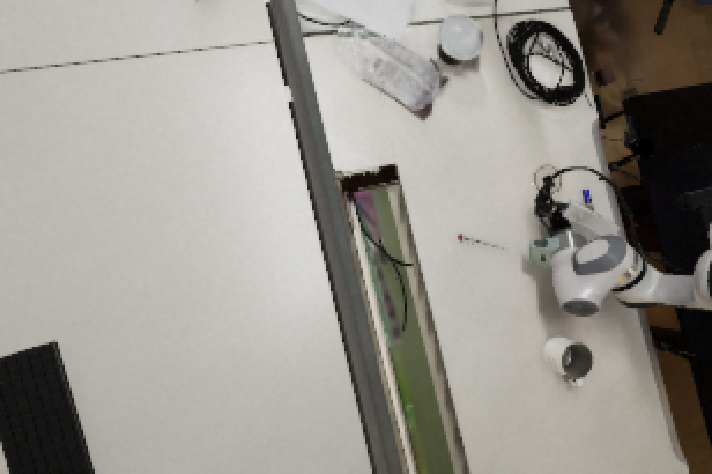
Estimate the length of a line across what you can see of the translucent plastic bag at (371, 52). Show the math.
Real size ≈ 29.2 cm
Endpoints: (337, 28), (436, 97)
Size in the image = √((436 - 337)² + (97 - 28)²) = 121 px
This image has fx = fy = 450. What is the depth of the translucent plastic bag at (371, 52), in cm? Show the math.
Distance = focal length × real size / size in the image = 450 × 29.2 / 121 = 108.6 cm
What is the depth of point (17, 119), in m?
0.932
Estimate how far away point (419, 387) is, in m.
1.197
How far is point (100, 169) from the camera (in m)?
0.959
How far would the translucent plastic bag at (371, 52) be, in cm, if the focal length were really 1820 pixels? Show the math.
Distance = focal length × real size / size in the image = 1820 × 29.2 / 121 = 439.2 cm
